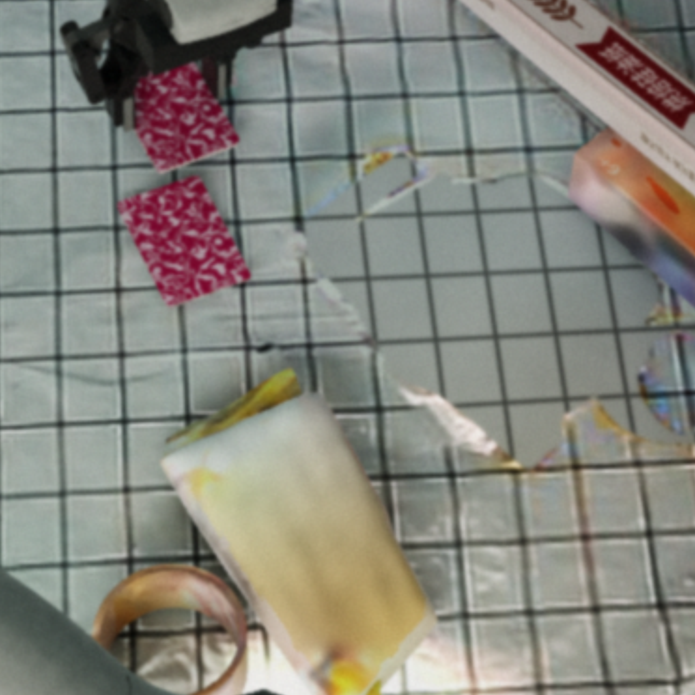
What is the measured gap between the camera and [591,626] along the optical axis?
154.9 cm

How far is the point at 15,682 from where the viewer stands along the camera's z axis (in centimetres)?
87.7

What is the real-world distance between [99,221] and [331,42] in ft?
0.692

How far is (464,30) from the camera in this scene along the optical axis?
178.8cm

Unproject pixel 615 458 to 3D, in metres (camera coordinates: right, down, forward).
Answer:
(0.163, 0.067, 1.610)

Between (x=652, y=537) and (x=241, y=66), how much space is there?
434 millimetres

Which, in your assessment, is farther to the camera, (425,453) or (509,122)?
(509,122)

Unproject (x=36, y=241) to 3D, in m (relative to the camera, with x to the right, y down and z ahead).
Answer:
(-0.198, -0.067, 1.685)

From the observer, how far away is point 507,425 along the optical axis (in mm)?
1621

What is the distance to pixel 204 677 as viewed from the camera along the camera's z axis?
60.03 inches

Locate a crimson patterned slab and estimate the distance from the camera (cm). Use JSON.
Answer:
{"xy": [163, 236], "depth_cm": 168.5}

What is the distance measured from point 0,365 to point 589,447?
365mm

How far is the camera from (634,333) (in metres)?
1.660

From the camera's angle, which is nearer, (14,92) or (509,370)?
(509,370)

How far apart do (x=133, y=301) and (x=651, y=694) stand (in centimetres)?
40.7

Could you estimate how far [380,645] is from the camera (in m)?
1.491

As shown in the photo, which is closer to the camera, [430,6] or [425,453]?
[425,453]

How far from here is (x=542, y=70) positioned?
172.6cm
